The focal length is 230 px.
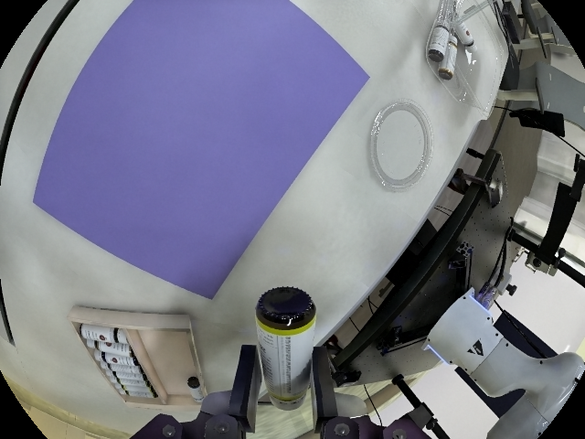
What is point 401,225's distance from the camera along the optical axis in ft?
1.05

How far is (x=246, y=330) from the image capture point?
11.78 inches

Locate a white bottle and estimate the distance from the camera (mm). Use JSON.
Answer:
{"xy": [278, 347], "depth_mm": 76}

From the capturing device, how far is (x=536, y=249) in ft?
1.34

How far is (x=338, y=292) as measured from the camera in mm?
329

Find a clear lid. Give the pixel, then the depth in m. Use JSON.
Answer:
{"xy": [413, 141], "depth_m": 0.267}

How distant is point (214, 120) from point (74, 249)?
220mm

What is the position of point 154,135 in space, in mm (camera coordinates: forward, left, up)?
(172, 127, 77)

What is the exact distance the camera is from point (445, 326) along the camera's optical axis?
0.36 meters

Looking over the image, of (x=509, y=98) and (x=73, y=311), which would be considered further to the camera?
(x=509, y=98)

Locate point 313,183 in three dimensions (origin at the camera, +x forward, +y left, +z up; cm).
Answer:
(24.6, -2.3, 4.0)

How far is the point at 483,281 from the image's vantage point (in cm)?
54.7

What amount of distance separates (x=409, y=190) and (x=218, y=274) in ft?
0.93

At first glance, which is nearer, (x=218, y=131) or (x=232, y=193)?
(x=218, y=131)

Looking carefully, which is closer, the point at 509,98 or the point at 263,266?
the point at 263,266

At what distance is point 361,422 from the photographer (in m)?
0.06

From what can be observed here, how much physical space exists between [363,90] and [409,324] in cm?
46.0

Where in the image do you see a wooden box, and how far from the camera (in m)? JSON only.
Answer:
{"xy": [170, 337], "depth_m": 0.259}

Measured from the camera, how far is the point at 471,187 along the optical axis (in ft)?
1.17

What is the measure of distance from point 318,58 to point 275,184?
141mm

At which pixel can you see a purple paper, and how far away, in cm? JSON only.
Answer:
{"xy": [199, 180], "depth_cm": 20.3}
